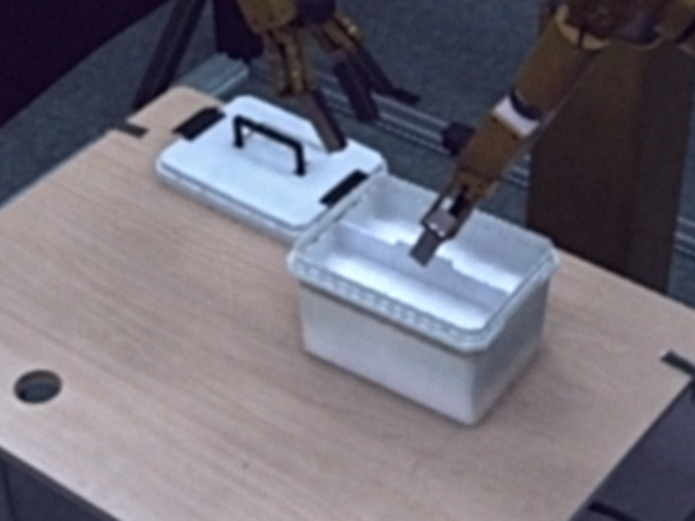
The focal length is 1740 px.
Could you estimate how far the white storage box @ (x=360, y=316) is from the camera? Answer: ~5.8 feet
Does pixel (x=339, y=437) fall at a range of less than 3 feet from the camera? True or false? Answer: False
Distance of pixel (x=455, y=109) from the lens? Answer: ~10.8 feet
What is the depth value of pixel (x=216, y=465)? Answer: ~5.7 feet
